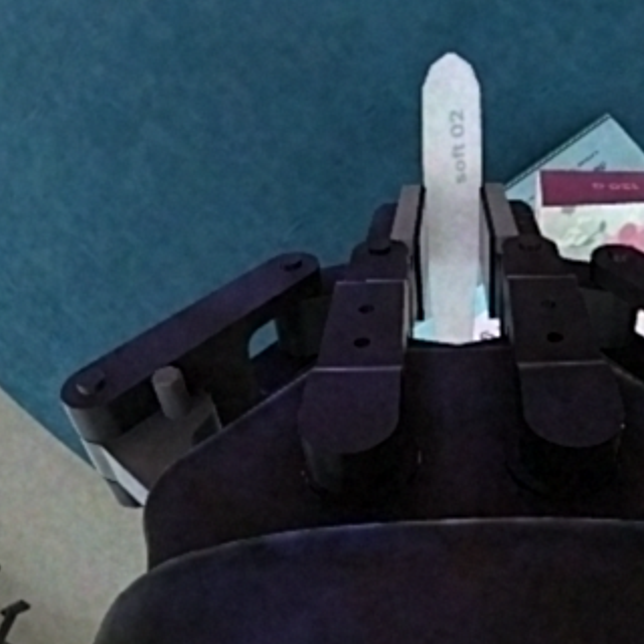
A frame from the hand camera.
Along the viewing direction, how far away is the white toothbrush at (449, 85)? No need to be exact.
13 centimetres
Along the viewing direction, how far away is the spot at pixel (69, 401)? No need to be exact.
9 centimetres
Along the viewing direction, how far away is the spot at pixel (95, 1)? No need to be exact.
28 centimetres
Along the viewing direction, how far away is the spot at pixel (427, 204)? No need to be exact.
15 centimetres
